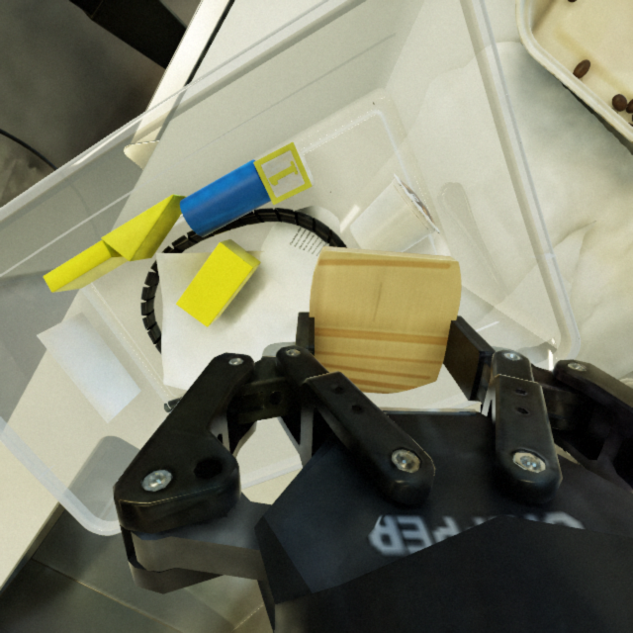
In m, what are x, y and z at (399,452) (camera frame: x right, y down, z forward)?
(0.017, 0.028, 0.073)

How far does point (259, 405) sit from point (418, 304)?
0.079 metres

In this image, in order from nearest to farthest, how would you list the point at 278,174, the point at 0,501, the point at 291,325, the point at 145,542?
the point at 145,542 < the point at 278,174 < the point at 291,325 < the point at 0,501

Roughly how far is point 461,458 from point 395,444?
0.019 m

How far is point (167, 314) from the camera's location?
29.6 centimetres

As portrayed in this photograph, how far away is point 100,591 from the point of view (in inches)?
27.86

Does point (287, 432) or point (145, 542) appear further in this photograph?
point (287, 432)

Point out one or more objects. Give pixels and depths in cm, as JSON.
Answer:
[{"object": "wooden plaque", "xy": [399, 339], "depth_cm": 15.9}, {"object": "small cup", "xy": [396, 215], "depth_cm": 22.7}, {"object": "yellow rectangular block", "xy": [223, 266], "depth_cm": 26.0}, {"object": "yellow wedge", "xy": [137, 237], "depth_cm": 25.3}]

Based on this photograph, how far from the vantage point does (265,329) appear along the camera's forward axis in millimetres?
299

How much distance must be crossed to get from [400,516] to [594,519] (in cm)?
3.7

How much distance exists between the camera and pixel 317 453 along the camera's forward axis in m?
0.086

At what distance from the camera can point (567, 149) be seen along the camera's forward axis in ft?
0.813

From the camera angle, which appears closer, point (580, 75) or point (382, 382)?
point (382, 382)

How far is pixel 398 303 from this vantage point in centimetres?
15.2

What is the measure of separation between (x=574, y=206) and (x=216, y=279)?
0.880 ft

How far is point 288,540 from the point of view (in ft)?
0.206

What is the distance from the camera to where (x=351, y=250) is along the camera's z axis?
0.146 m

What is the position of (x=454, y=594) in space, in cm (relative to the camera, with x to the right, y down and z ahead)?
(1.4, 2.9, 3.7)
